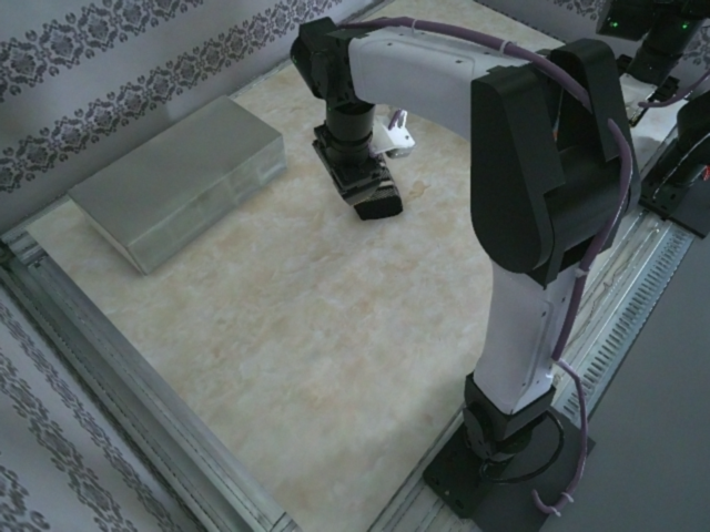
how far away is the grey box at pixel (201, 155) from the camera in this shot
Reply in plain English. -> The grey box at pixel (201, 155) has a depth from the camera of 28.4 in.
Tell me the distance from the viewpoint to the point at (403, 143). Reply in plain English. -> The point at (403, 143) is at a depth of 23.6 in.
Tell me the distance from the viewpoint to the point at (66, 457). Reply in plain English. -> The point at (66, 457) lies at roughly 14.7 in from the camera.
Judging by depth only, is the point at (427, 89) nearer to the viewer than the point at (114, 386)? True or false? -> true
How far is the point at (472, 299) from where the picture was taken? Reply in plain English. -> The range from the camera to the point at (472, 299) is 27.1 in.
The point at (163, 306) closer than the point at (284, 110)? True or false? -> true
